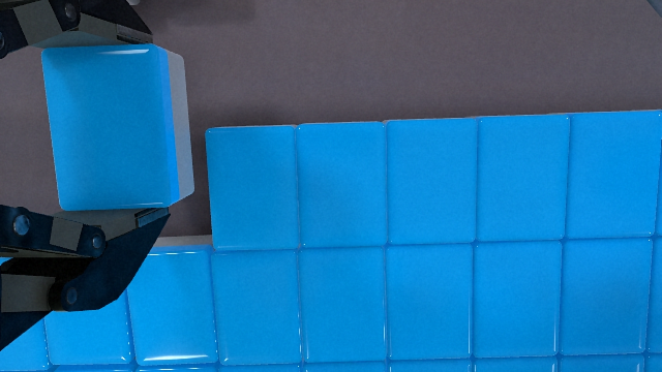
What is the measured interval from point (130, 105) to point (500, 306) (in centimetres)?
16.2

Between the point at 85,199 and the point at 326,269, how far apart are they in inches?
3.70

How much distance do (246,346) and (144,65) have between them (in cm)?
12.3

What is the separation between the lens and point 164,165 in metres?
0.146

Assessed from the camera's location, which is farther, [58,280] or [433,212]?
[433,212]

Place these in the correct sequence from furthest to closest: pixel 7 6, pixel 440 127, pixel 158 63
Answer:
pixel 440 127
pixel 158 63
pixel 7 6

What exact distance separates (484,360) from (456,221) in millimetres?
63

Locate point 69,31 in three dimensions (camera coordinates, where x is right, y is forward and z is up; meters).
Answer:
(-0.067, 0.119, 0.040)

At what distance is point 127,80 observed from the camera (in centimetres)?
14.2

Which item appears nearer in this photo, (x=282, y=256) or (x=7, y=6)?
(x=7, y=6)

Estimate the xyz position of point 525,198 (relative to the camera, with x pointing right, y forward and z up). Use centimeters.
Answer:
(7.9, 18.7, -0.5)

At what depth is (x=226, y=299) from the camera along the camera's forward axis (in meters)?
0.196

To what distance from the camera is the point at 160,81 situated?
0.143m

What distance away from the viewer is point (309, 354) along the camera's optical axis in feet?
0.653

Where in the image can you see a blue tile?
[119, 144]

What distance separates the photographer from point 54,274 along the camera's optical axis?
0.124 m

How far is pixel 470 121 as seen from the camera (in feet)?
0.601

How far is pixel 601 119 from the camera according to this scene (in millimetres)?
182
